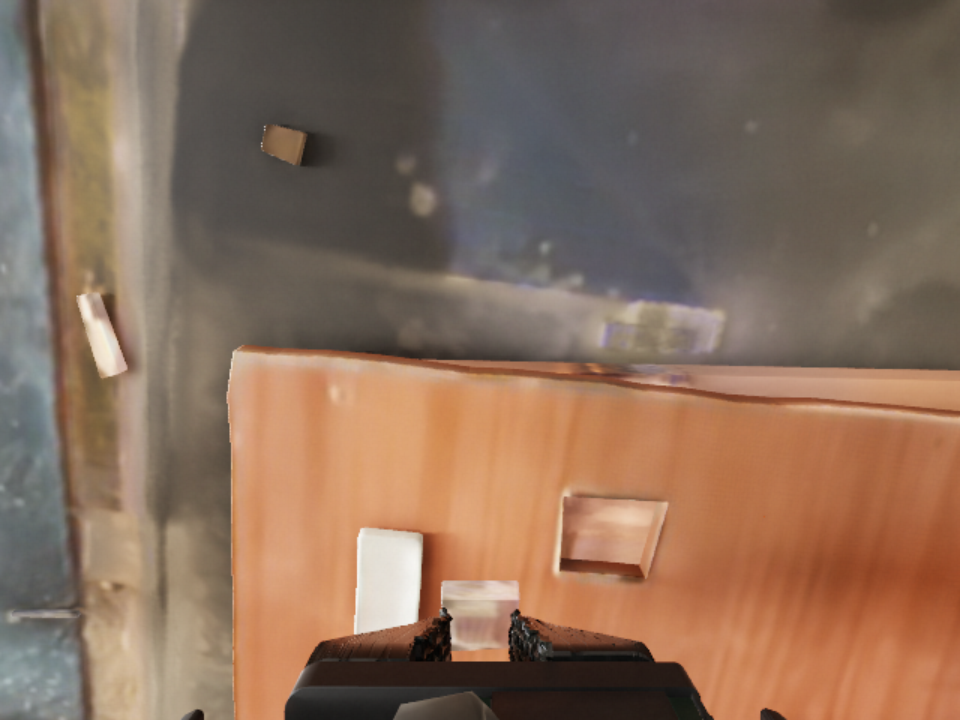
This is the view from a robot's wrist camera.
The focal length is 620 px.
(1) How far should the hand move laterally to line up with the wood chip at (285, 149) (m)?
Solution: Left 0.065 m
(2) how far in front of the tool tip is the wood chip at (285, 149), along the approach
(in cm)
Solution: About 2.3 cm
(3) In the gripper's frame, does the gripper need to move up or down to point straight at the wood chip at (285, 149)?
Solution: Up
